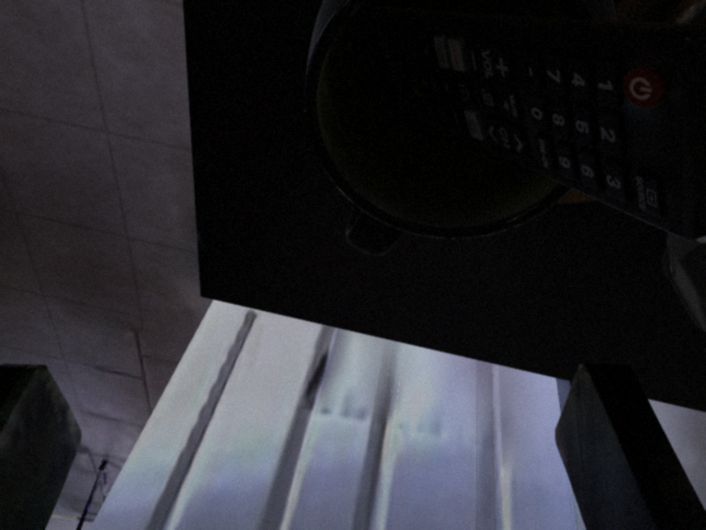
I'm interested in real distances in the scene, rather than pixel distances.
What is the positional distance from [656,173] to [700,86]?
0.83 inches

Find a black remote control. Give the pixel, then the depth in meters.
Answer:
(606, 89), 0.115 meters

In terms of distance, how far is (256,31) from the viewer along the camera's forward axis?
0.275 meters

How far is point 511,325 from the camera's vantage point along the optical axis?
37.2 cm

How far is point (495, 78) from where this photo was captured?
15.4cm

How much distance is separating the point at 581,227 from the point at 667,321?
0.095 m

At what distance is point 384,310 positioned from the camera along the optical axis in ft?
1.259

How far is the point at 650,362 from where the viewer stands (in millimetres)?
371

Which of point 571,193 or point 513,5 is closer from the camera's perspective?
point 513,5

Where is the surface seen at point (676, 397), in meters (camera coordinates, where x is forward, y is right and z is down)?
(0.388, 0.229, 0.094)

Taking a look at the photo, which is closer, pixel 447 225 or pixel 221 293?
pixel 447 225

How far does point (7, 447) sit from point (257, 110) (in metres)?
0.250

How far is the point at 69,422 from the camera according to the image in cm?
9.5

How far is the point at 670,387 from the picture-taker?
0.383m

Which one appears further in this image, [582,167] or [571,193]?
[571,193]

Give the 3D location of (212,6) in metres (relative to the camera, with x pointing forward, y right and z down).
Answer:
(0.271, -0.069, -0.128)

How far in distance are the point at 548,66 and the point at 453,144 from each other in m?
0.117

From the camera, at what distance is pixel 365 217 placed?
0.211m
